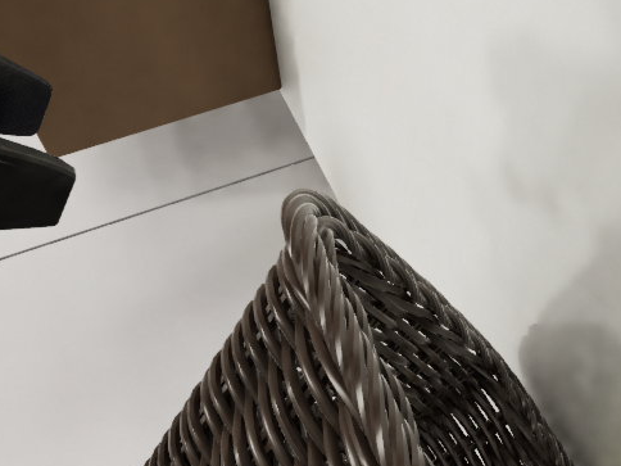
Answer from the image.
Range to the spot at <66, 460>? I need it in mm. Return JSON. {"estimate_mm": 534}
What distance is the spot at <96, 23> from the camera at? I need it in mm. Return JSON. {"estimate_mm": 551}
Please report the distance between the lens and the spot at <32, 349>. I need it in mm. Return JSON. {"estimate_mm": 597}
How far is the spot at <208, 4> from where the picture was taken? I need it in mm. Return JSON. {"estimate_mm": 572}
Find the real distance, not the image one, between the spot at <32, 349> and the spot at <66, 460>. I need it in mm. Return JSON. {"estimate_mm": 110}
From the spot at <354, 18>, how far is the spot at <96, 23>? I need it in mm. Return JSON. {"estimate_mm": 255}
